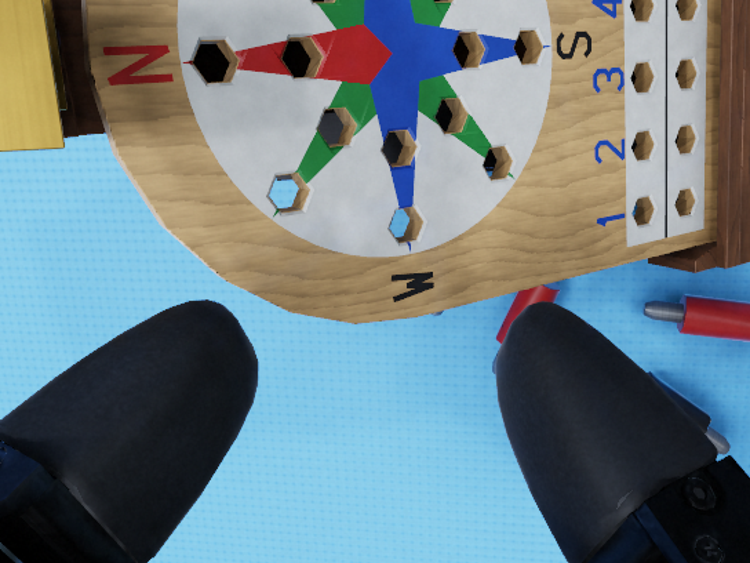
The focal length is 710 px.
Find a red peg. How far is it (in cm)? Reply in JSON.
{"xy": [735, 323], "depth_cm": 24.3}
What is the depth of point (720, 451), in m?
0.26
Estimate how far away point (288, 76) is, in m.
0.15
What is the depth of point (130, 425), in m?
0.08
